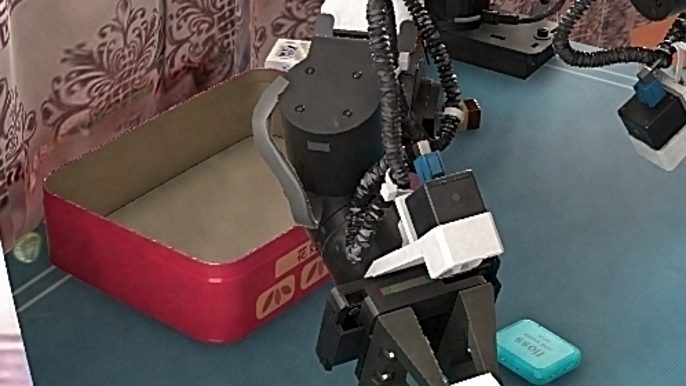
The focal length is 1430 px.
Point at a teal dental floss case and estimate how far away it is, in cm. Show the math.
Position in the image: (542, 356)
Edges: (498, 331), (566, 372)
Apparent span = √((566 − 498)² + (372 − 331)²) = 79 px
Physical span ≈ 5.2 cm
Depth = focal length × physical span / apparent span = 1430 × 5.2 / 79 = 94.1 cm
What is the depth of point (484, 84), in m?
1.25
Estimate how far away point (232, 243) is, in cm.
105.5
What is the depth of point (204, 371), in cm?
93.6
